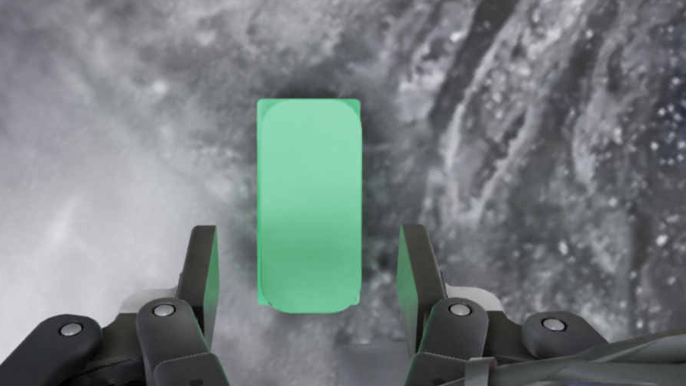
Lining up with the green block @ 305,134 — what's the left/right and up/down move for the gripper, in inches? Roughly is fine. Answer in a sentence. -> To line the gripper up with the green block, it should move 0 inches left and 1 inch up.
To have my jaws aim straight at point 292,37, which way in my camera view: up or down? Answer in a sentence. -> Judging by the wrist camera, the tool tip reaches alignment with point 292,37 by moving up.
Give the along-axis distance from the fingertip plane to point 292,37. (in inches) Roughly is fine. Answer in a sentence. -> Projected onto the approach axis, the distance from the fingertips to point 292,37 comes to 3 inches.
Estimate how much forward motion is left before the fingertips come level with point 314,113. (in inches) Roughly is fine. Answer in a sentence. -> Point 314,113 lies ahead of the gripper tips, along the gripper axis, by 1 inch.
Would a 2 inches advance of the TCP along its approach vector fall short of the green block? Write 1 for yes and 0 for no. -> 0
